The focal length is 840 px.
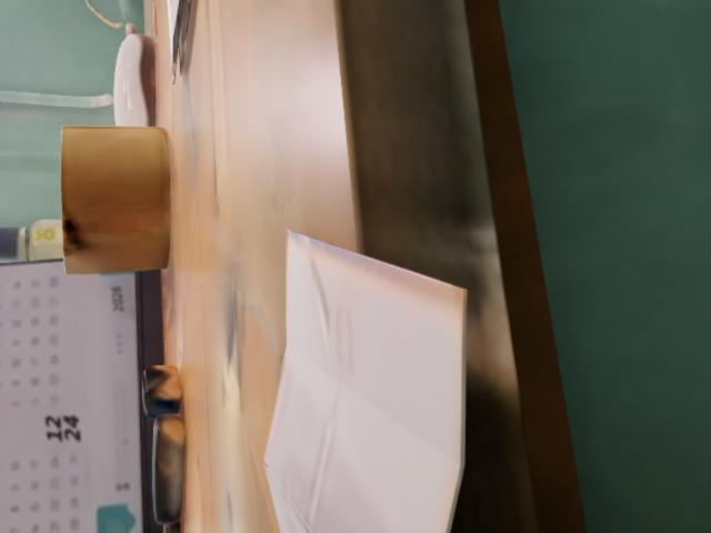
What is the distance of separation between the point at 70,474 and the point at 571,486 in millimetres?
400

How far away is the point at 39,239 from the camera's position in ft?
2.131

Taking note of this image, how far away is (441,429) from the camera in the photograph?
0.108m

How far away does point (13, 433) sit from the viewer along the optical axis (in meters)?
0.587

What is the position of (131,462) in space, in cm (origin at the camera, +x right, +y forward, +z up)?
(-15.5, 58.4, -13.6)

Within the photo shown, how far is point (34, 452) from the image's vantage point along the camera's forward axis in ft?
1.915

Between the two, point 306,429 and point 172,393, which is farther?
point 172,393

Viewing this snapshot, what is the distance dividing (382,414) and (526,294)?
63.4 centimetres

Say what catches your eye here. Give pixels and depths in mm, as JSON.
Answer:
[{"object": "white desk lamp", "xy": [142, 93], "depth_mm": 632}, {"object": "tape roll", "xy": [120, 217], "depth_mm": 516}]

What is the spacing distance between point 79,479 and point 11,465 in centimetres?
4.8

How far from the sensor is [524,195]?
2.544 ft

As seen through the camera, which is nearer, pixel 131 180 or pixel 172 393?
pixel 172 393

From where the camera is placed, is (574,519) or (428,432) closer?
(428,432)

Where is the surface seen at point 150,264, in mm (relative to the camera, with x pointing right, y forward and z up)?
(-133, 547, 1)

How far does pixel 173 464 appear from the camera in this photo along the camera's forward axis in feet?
1.549

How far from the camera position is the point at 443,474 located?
0.106 m

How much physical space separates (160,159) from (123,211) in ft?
0.134

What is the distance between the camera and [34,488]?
1.896ft
